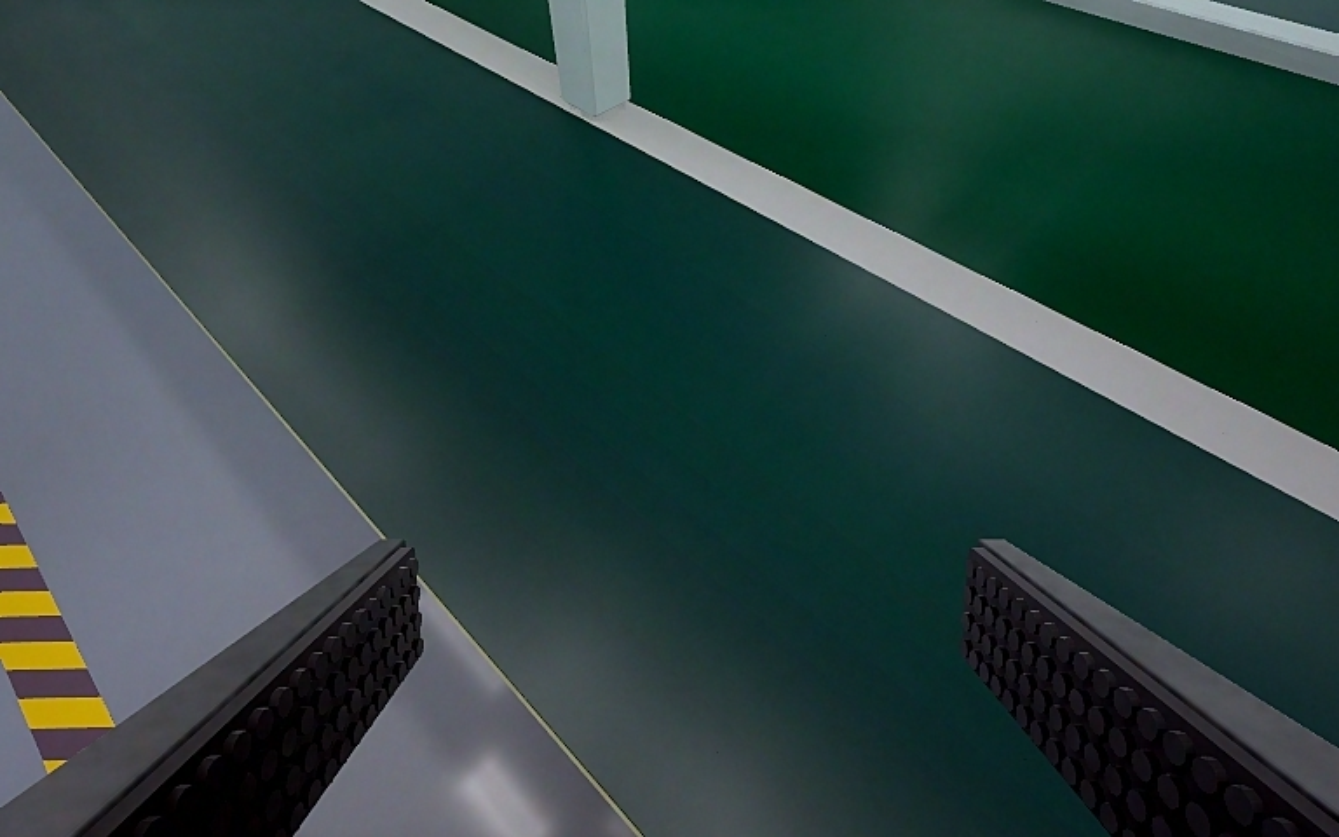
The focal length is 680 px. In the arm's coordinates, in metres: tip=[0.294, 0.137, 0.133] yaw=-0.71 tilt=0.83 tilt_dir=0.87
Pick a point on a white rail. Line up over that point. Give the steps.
White rail: pixel (1280, 455)
Where the gripper would land: (684, 740)
Error right in the picture ≈ 0.281 m
Error up in the picture ≈ 0.123 m
Picture right, in the arm's axes = (cos(yaw), sin(yaw)) = (cos(-0.71), sin(-0.71)) = (0.758, -0.652)
Picture up, in the arm's axes = (-sin(yaw), cos(yaw)) = (0.652, 0.758)
Move = error right × picture right + error up × picture up = 0.281 × (0.758, -0.652) + 0.123 × (0.652, 0.758) = (0.293, -0.090) m
Goal = tip + move = (0.294, 0.137) + (0.293, -0.090) = (0.587, 0.047) m
Length of the move = √(0.293² + (-0.090)²) = 0.307 m
Lined up before moving (within 0.02 m)? 0.307 ≥ 0.02, so no
